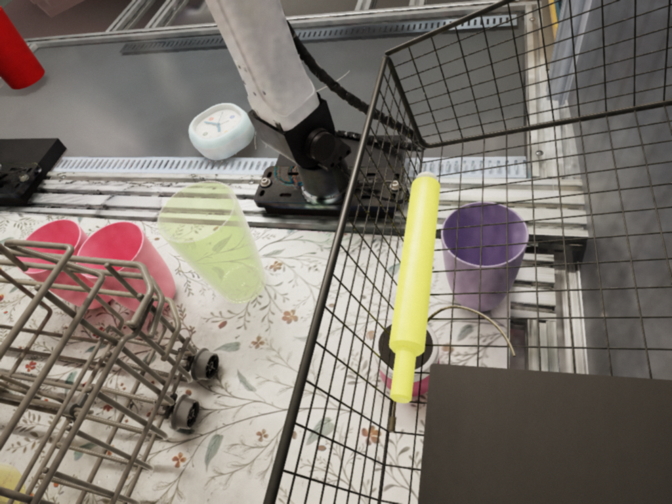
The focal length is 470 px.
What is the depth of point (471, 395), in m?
0.182
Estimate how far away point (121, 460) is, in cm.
43.8
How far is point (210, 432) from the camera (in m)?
0.481
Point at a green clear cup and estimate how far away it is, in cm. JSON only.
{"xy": [197, 223], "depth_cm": 53.2}
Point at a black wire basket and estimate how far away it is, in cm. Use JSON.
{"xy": [306, 365], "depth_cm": 14.8}
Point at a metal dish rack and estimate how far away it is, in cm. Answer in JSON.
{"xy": [200, 361], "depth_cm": 49.6}
